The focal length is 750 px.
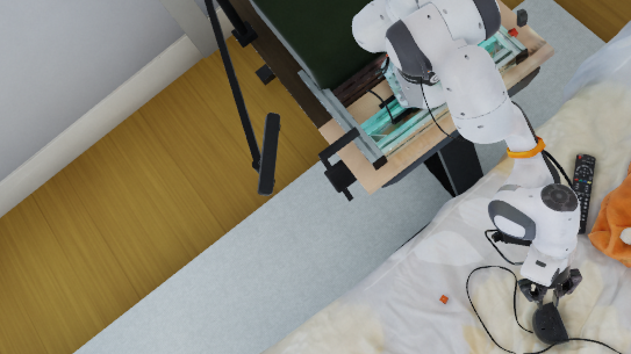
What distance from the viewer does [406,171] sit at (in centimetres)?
201.2

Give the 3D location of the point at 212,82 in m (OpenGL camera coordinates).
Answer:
(-0.436, 0.397, -3.175)

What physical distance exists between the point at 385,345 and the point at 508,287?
0.330 meters

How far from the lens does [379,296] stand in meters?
1.880

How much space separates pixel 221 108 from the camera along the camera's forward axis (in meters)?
3.108

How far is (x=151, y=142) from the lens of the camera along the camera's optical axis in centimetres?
314.0

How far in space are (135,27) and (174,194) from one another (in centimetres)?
67.2

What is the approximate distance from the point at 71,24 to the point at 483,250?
1.770m

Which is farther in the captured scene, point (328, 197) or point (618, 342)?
point (328, 197)

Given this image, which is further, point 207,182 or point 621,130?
point 207,182

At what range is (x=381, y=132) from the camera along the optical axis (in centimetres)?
202.4

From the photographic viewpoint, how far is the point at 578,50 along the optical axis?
8.989ft

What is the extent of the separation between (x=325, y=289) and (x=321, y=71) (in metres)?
0.924

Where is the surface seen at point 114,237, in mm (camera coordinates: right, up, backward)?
(-801, -241, -3001)

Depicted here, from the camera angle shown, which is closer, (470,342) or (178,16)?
(470,342)

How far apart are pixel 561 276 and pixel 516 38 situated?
2.366ft

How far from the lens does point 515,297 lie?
175.2 cm

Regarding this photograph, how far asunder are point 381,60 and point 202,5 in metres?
1.234

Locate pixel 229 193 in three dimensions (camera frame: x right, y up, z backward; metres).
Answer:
(-0.335, -0.064, -2.931)

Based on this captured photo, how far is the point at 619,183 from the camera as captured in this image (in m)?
1.788

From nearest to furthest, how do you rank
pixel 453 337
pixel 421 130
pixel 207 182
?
pixel 453 337 → pixel 421 130 → pixel 207 182

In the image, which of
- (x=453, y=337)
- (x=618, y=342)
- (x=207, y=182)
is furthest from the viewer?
(x=207, y=182)

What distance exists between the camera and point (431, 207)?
2.656m
